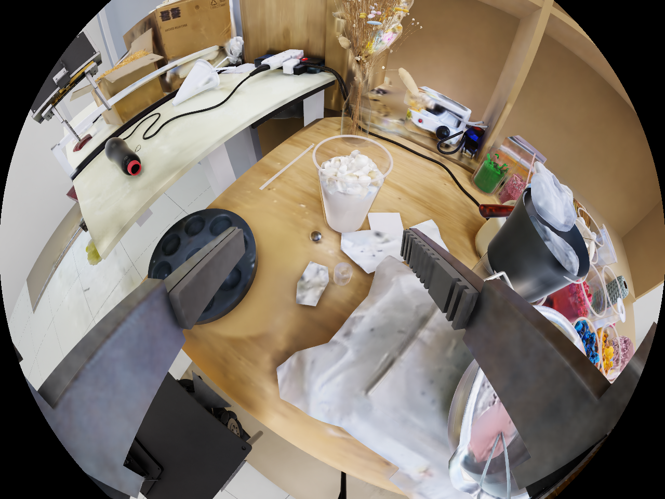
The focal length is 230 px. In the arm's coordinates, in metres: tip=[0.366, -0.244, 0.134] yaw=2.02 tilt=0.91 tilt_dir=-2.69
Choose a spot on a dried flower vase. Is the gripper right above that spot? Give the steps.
Dried flower vase: at (384, 35)
Going straight down, the gripper lands at: (322, 327)
Error right in the image ≈ 0.093 m
Error up in the image ≈ 0.368 m
Image right, in the arm's axes = (cos(yaw), sin(yaw)) = (cos(2.02), sin(2.02)) = (-0.434, 0.901)
Image up, in the arm's axes = (-sin(yaw), cos(yaw)) = (-0.901, -0.434)
Move = error right × image right + error up × image up = 0.093 × (-0.434, 0.901) + 0.368 × (-0.901, -0.434) = (-0.372, -0.076) m
Target = tip + move = (0.366, -0.244) + (-0.372, -0.076) = (-0.006, -0.320) m
Distance to move = √((-0.372)² + (-0.076)²) = 0.380 m
Lined up (within 0.02 m)? 0.380 ≥ 0.02, so no
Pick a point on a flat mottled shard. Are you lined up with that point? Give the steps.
Flat mottled shard: at (310, 284)
Going straight down, the gripper lands at: (322, 327)
Error right in the image ≈ -0.015 m
Error up in the image ≈ 0.055 m
Image right, in the arm's axes = (cos(yaw), sin(yaw)) = (cos(2.02), sin(2.02)) = (-0.434, 0.901)
Image up, in the arm's axes = (-sin(yaw), cos(yaw)) = (-0.901, -0.434)
Move = error right × image right + error up × image up = -0.015 × (-0.434, 0.901) + 0.055 × (-0.901, -0.434) = (-0.043, -0.037) m
Target = tip + move = (0.366, -0.244) + (-0.043, -0.037) = (0.323, -0.281) m
Distance to move = √((-0.043)² + (-0.037)²) = 0.057 m
Lined up (within 0.02 m)? 0.057 ≥ 0.02, so no
